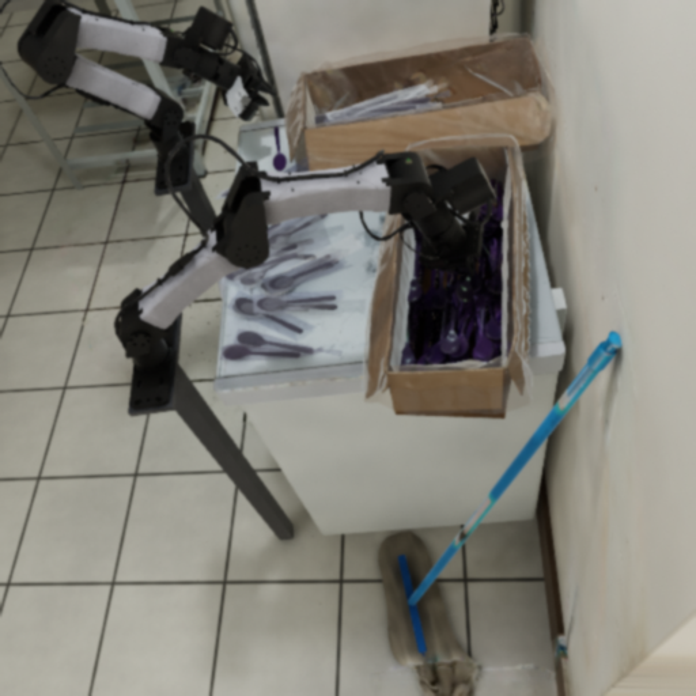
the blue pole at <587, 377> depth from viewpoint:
0.98 metres
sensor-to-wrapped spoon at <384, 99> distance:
1.49 metres
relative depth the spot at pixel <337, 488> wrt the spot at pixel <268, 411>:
0.34 metres
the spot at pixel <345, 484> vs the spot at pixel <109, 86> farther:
The spot at pixel <345, 484>
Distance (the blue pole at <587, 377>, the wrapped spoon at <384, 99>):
0.81 metres
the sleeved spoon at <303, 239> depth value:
1.41 metres
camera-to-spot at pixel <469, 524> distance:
1.42 metres
